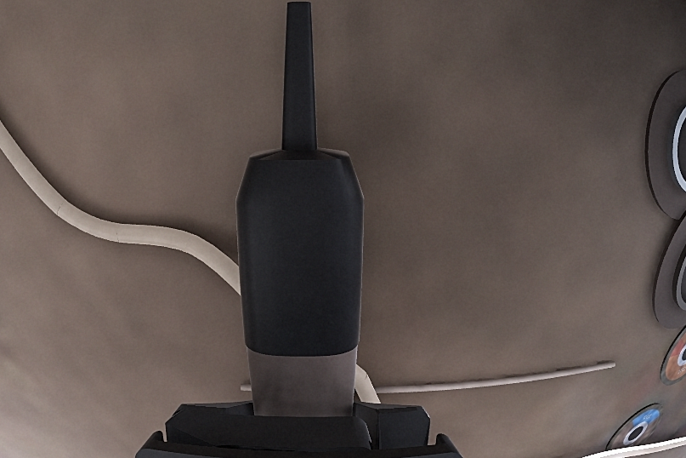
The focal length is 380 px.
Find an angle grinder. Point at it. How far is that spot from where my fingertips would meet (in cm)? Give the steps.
Where the fingertips would meet: pixel (304, 411), depth ~ 19.8 cm
Angle grinder: pixel (300, 351), depth ~ 14.4 cm
Forward = object depth - fingertip depth = 14.4 - 19.8 = -5.4 cm
Right of the fingertips ~ 0.0 cm
Down from the fingertips ~ -5.3 cm
Distance = sqrt(forward**2 + right**2 + down**2) = sqrt((-5.4)**2 + 0.0**2 + (-5.3)**2) = 7.6 cm
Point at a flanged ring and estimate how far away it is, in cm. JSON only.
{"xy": [676, 143], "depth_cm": 14.5}
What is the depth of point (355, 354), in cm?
15.4
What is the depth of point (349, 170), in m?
0.128
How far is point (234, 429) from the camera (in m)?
0.117
